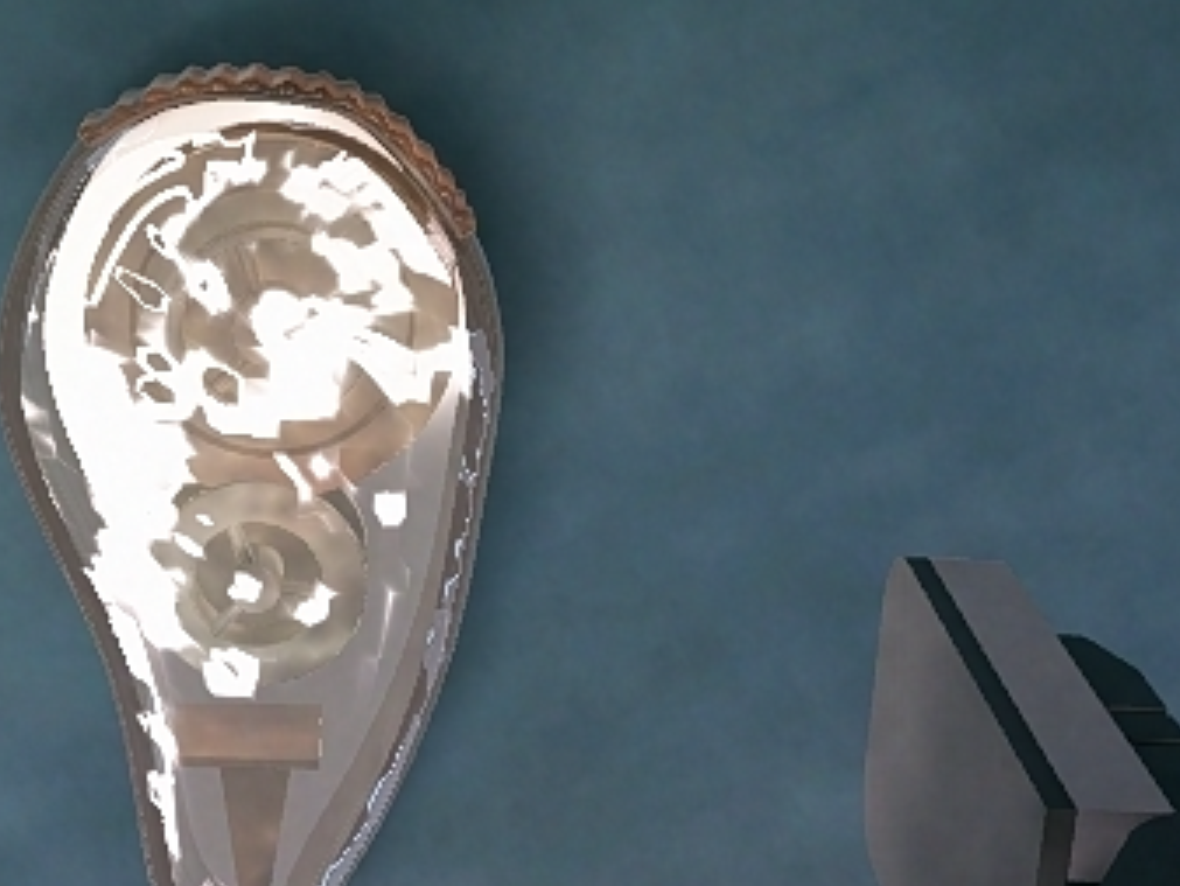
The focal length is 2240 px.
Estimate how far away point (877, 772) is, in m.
0.150
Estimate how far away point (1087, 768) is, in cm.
11.7
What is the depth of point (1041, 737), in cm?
12.0
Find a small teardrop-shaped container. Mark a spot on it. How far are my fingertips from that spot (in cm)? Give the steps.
Where the fingertips would meet: at (373, 664), depth ≈ 15.1 cm
Small teardrop-shaped container: at (257, 323), depth ≈ 19.1 cm
Ahead = object depth - fingertip depth = 19.1 - 15.1 = 4.0 cm
Right of the fingertips ≈ -1.1 cm
Down from the fingertips ≈ -2.2 cm
Total distance = √(ahead² + right² + down²) = √(4.0² + (-1.1)² + (-2.2)²) = 4.7 cm
